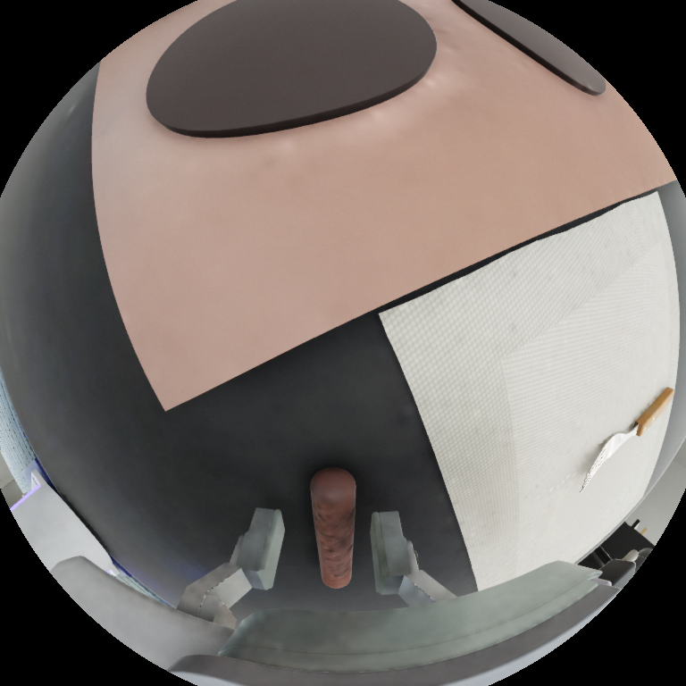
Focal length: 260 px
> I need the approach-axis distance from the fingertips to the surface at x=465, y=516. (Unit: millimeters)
Looks like 12mm.
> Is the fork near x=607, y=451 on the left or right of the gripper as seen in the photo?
My answer: right.
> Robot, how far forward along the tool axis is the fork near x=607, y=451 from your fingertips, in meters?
0.009m along the approach axis.
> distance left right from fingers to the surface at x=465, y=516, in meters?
That's 0.081m right.
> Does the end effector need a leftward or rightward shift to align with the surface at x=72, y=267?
Left for the surface at x=72, y=267.
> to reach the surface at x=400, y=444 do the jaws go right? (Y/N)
Y
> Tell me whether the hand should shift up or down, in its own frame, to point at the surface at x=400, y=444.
It's up.
